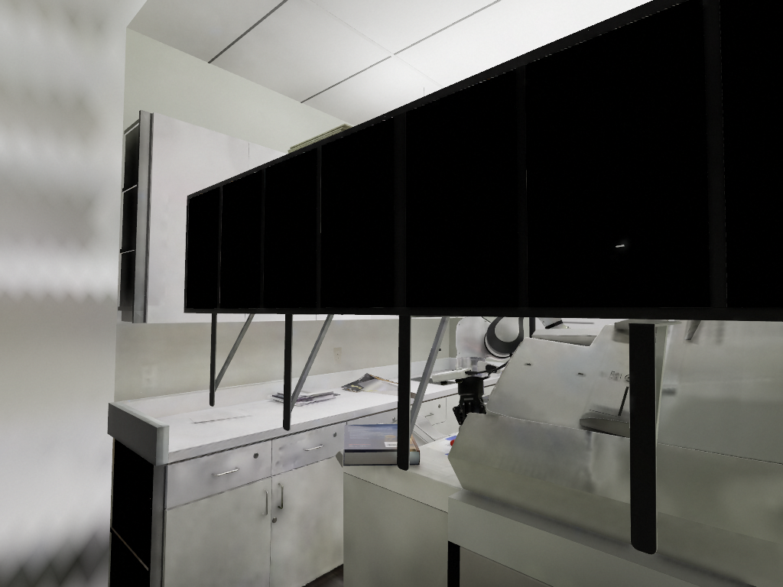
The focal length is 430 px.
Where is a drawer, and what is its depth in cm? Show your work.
Location: (283, 456)
Opposite edges: (304, 431), (312, 463)
Size in pixels = sqrt((312 - 304)^2 + (463 - 431)^2) = 33 px
Real size: about 16.6 cm
Depth = focal length * real size / size in pixels = 430 * 16.6 / 33 = 216.3 cm
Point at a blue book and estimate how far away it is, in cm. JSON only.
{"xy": [376, 438], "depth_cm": 118.7}
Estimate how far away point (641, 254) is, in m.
0.57
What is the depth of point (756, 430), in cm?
62.7
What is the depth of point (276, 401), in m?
2.49
